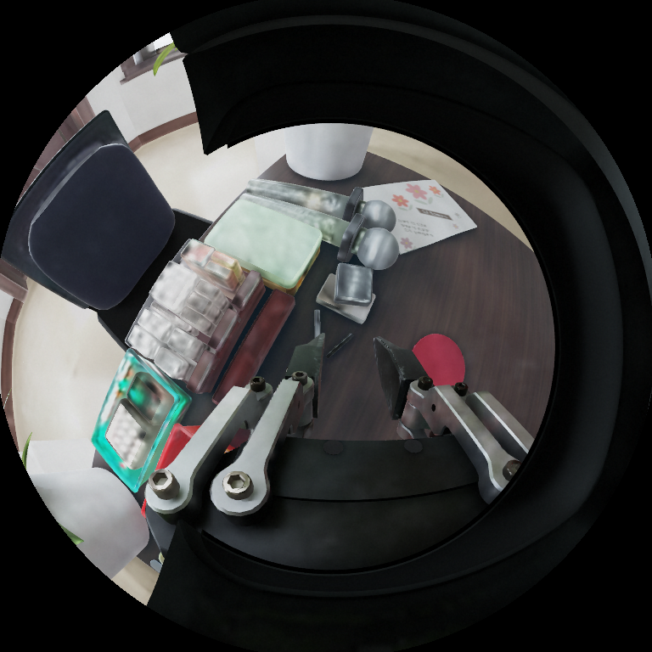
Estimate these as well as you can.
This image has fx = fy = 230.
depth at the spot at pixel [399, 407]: 85 millimetres.
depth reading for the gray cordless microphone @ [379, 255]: 255 millimetres.
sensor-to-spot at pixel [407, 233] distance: 324 millimetres.
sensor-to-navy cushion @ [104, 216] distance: 303 millimetres.
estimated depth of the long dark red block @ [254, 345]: 236 millimetres.
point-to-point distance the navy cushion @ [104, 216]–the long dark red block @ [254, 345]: 507 millimetres.
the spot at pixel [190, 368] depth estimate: 207 millimetres.
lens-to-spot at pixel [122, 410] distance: 176 millimetres.
